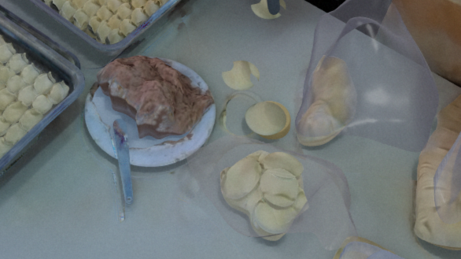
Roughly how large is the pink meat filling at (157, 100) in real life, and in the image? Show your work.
Real size ≈ 17.9 cm
Edge pixels: (113, 60), (190, 130)
Size in pixels = √((190 - 113)² + (130 - 60)²) = 104 px
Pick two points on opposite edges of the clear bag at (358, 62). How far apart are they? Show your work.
Real size ≈ 20.3 cm
Edge pixels: (310, 60), (429, 67)
Size in pixels = √((429 - 310)² + (67 - 60)²) = 119 px
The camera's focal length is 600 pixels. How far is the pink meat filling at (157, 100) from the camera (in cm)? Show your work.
Depth = focal length · real size / size in pixels = 600 · 17.9 / 104 = 103.3 cm
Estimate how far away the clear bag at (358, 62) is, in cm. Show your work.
Depth = focal length · real size / size in pixels = 600 · 20.3 / 119 = 102.4 cm
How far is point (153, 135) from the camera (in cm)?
104.1
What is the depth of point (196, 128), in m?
1.050
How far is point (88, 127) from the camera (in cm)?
103.8
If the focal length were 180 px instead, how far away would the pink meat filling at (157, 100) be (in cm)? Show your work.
Depth = focal length · real size / size in pixels = 180 · 17.9 / 104 = 31.0 cm
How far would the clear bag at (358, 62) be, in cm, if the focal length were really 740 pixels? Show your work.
Depth = focal length · real size / size in pixels = 740 · 20.3 / 119 = 126.2 cm
